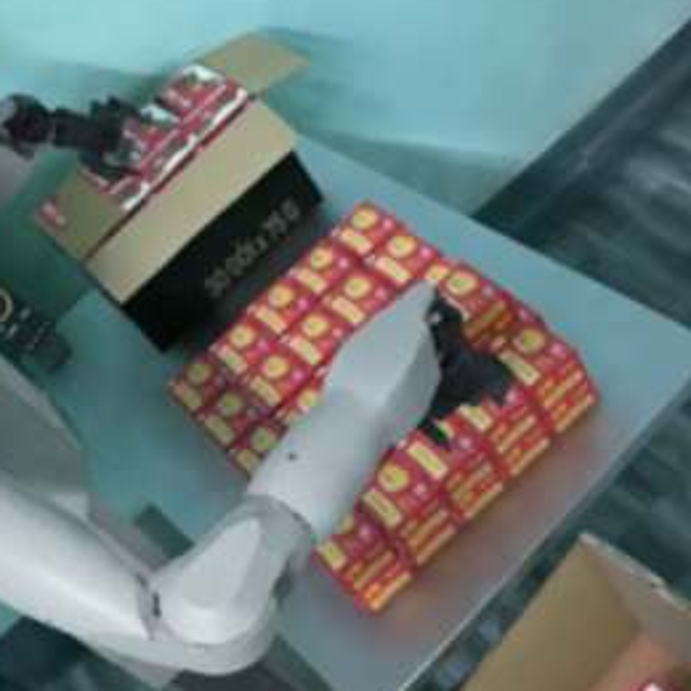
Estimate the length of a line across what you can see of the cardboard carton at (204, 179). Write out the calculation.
Real size ≈ 43.4 cm
Edge pixels: (95, 286), (274, 111)
Size in the image = √((274 − 95)² + (286 − 111)²) = 250 px
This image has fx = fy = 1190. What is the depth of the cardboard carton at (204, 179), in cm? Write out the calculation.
Depth = focal length × real size ÷ size in the image = 1190 × 43.4 ÷ 250 = 206.6 cm
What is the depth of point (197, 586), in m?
1.131
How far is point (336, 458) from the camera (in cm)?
122.2
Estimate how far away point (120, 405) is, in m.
2.220
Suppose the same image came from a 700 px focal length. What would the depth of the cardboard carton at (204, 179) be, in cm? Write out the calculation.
Depth = focal length × real size ÷ size in the image = 700 × 43.4 ÷ 250 = 121.5 cm
